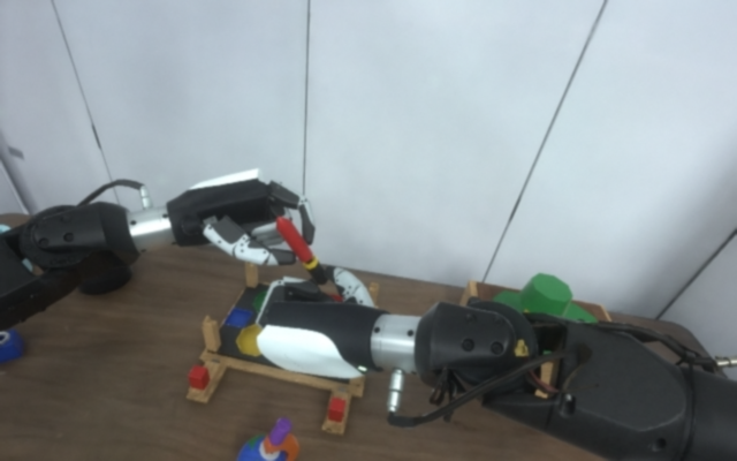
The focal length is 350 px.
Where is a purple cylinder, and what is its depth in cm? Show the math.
Location: (280, 428)
Edges: (272, 444), (287, 419)
Apparent span = sqrt((287 - 272)**2 + (444 - 419)**2) = 29 px
Actual span ~ 2.6 cm
Depth = focal length * actual span / apparent span = 350 * 2.6 / 29 = 31.4 cm
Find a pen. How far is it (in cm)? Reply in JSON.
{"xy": [283, 225], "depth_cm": 36.7}
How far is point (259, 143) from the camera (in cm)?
64.6
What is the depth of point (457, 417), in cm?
48.6
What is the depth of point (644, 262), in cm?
68.7
